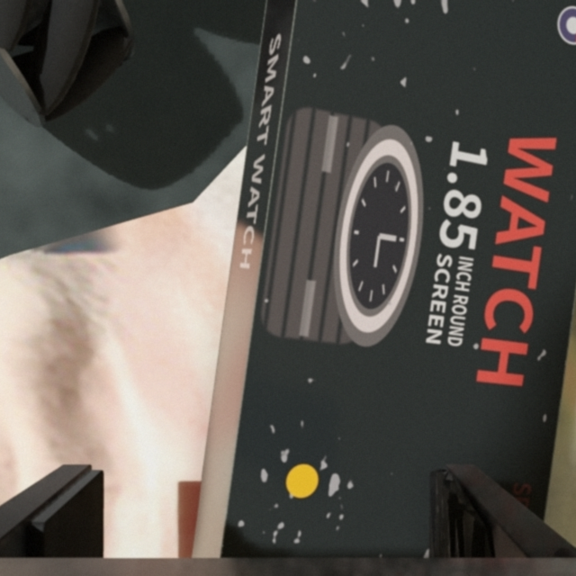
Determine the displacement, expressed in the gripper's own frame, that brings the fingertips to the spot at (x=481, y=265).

right: 2.2 inches, up: 2.3 inches, forward: 1.8 inches

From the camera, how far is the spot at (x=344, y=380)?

8.7 inches

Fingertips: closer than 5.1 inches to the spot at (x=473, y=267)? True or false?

true

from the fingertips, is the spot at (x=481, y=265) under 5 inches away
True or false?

true

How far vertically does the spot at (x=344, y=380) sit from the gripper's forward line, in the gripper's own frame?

up: 1.2 inches

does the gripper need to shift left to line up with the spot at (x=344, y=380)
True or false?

false

